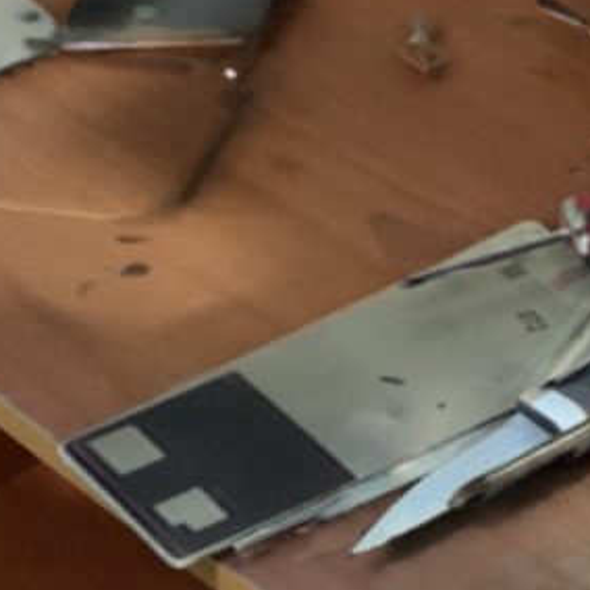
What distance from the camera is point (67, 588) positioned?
1.610 m

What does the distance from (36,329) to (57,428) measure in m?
0.044

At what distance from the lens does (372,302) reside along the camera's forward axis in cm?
126.2

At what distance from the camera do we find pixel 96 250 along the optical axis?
51.17 inches

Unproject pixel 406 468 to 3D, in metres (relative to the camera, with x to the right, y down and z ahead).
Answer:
(0.030, 0.046, 1.210)

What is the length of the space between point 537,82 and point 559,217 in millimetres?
65

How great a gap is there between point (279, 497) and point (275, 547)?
15mm

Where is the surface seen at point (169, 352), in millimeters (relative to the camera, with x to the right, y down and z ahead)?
(-35, 16, 1261)

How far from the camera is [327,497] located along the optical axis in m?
1.202

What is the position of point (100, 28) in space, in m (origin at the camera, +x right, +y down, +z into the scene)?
(-0.059, -0.081, 1.377)

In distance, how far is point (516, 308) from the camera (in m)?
1.253

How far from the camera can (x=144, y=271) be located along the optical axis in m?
1.290

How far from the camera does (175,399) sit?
1237 mm

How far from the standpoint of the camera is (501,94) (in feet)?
4.391

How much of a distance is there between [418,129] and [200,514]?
0.585 feet

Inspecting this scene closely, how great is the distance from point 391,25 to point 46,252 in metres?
0.141

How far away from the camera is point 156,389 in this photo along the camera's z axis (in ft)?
4.098
